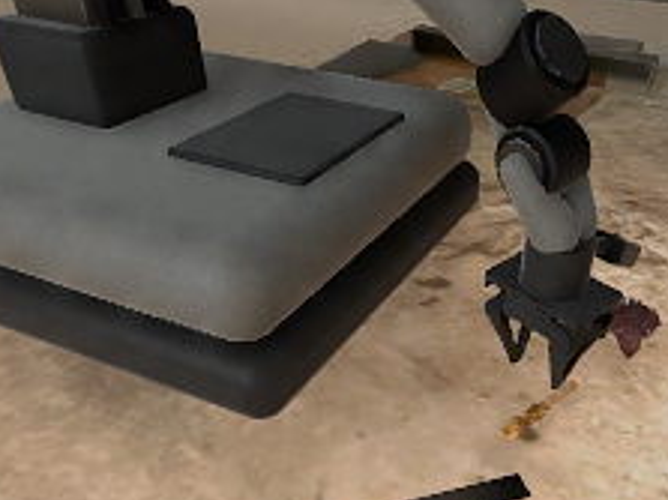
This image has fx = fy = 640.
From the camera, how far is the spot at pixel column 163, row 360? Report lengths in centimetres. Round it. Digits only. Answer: 56
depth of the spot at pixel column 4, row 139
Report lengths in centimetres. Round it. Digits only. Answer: 71
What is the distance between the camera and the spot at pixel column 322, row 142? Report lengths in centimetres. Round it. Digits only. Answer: 66
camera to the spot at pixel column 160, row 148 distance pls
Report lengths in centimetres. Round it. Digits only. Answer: 68
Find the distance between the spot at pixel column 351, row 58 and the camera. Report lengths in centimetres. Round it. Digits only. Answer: 158
